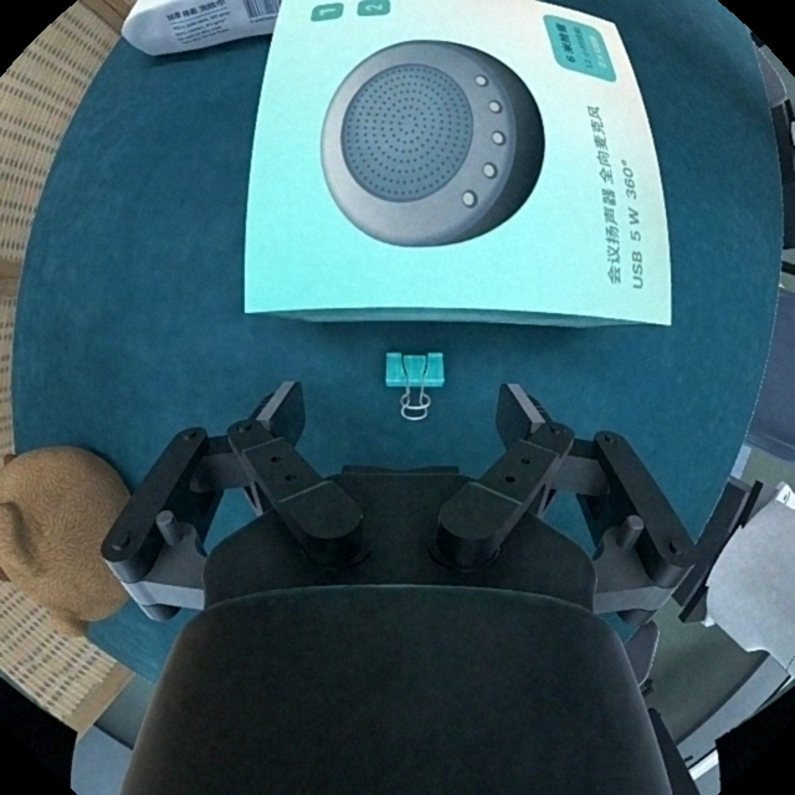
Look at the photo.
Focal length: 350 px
Along the approach direction, how far must the gripper still advance to reach the teal binder clip?
[A] 39 millimeters [B] 62 millimeters
=> [A]
What's the remaining forward stroke to pixel (x=118, y=425)?
[A] 42 millimeters [B] 79 millimeters
=> [A]
Which direction along each gripper axis, and how far, to get the fingertips on pixel (x=68, y=195)?
[A] left 300 millimeters, up 155 millimeters, forward 95 millimeters [B] right 300 millimeters, down 155 millimeters, forward 95 millimeters [C] left 300 millimeters, down 155 millimeters, forward 95 millimeters [D] right 300 millimeters, up 155 millimeters, forward 95 millimeters
=> [A]
What's the remaining forward stroke to pixel (x=680, y=169)?
[A] 127 millimeters [B] 86 millimeters [C] 58 millimeters [D] 189 millimeters
=> [B]
what's the in-plane offset to pixel (x=118, y=425) from the tool tip's line
[A] left 222 millimeters, down 46 millimeters [B] right 222 millimeters, down 46 millimeters [C] right 222 millimeters, up 46 millimeters [D] left 222 millimeters, up 46 millimeters
=> [A]
